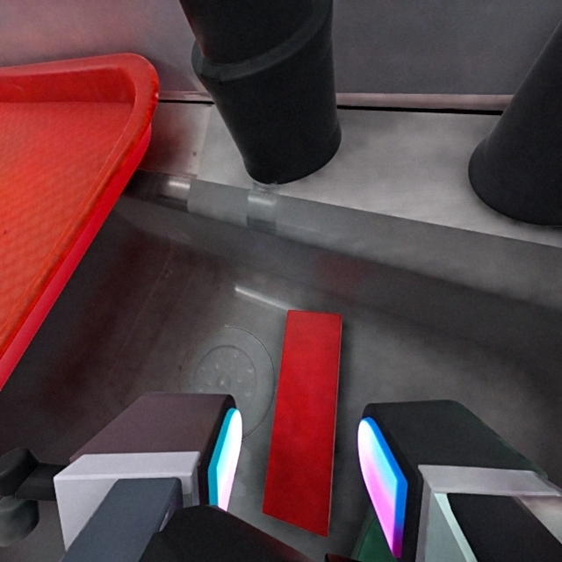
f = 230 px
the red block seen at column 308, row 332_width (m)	0.029
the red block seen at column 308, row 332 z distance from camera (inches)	4.6
